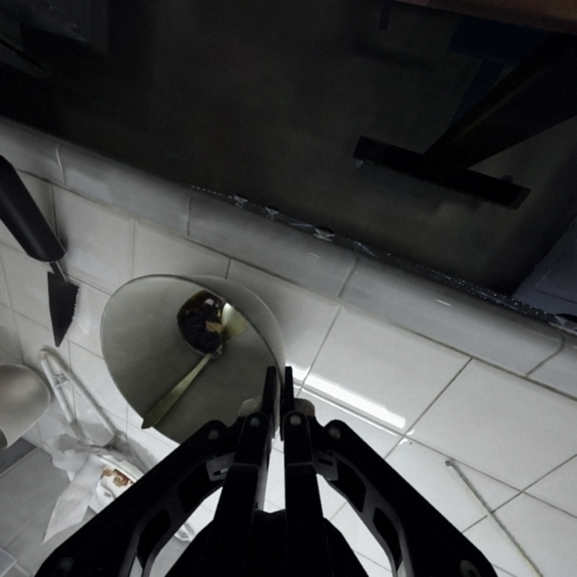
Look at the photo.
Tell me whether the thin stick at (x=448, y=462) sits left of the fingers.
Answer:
Nope.
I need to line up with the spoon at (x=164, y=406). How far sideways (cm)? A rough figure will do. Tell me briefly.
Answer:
From here, 10 centimeters left.
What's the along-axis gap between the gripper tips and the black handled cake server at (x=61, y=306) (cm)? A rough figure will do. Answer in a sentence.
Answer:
I'd say 12 centimeters.
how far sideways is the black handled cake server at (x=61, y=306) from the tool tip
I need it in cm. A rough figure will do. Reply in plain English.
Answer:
29 centimeters left to line up with the black handled cake server at (x=61, y=306).
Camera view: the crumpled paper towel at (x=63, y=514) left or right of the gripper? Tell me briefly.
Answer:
Left, that's it.
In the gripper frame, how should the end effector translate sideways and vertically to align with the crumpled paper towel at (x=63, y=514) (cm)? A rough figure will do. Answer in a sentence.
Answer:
To line the gripper up with the crumpled paper towel at (x=63, y=514) in its own frame, it should move 31 centimeters left and 28 centimeters down.
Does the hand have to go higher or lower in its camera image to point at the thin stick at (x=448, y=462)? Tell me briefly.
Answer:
Looks like down.
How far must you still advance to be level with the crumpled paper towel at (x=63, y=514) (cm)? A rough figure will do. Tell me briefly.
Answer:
5 centimeters forward.
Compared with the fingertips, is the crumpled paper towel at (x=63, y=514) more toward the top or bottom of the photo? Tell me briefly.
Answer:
The crumpled paper towel at (x=63, y=514) is nearer the bottom of the photo than the fingertips.
